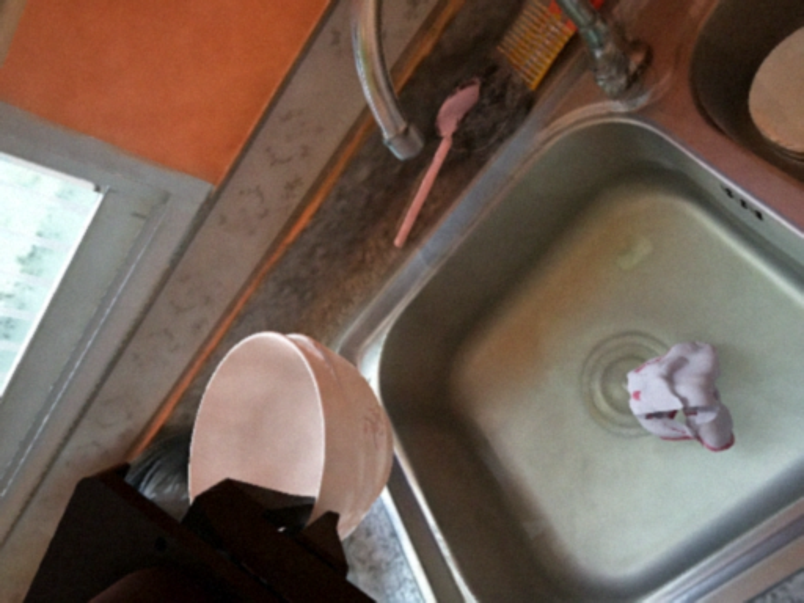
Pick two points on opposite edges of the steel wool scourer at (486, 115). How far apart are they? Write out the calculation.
Physical size ≈ 8.6 cm
Edges: (478, 153), (497, 65)
Size in the image = √((497 - 478)² + (153 - 65)²) = 90 px
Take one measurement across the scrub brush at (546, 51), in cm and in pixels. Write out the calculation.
Physical size ≈ 3.4 cm
Edges: (531, 39), (559, 61)
Size in the image = √((559 - 531)² + (61 - 39)²) = 36 px
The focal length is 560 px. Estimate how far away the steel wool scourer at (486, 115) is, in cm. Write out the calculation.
Distance = focal length · physical size / size in the image = 560 · 8.6 / 90 = 53.5 cm
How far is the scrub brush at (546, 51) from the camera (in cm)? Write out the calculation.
Distance = focal length · physical size / size in the image = 560 · 3.4 / 36 = 52.9 cm
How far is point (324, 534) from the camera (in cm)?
19.1
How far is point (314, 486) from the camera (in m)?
0.302
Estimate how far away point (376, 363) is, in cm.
66.8
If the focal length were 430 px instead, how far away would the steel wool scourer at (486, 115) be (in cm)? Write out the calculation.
Distance = focal length · physical size / size in the image = 430 · 8.6 / 90 = 41.1 cm
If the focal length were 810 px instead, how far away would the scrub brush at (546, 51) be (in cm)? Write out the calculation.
Distance = focal length · physical size / size in the image = 810 · 3.4 / 36 = 76.5 cm
